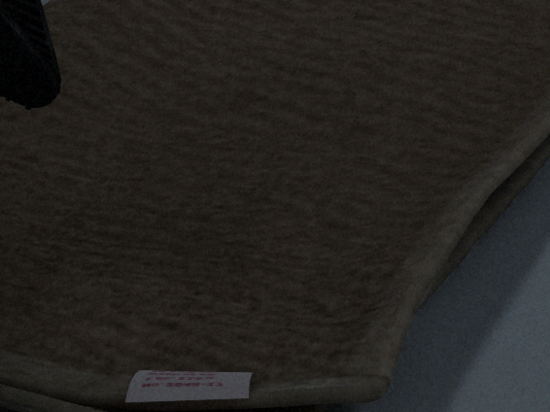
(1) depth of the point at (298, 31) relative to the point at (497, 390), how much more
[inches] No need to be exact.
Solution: About 6 in
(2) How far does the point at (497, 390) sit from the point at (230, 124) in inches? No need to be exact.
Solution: About 5 in
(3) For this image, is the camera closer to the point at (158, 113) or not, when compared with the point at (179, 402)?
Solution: No
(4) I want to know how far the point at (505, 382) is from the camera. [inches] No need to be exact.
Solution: About 36 in
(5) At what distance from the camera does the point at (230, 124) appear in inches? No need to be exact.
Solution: About 40 in
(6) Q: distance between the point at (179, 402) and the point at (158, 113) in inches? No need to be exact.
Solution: About 6 in
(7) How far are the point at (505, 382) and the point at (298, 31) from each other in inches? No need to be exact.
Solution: About 7 in
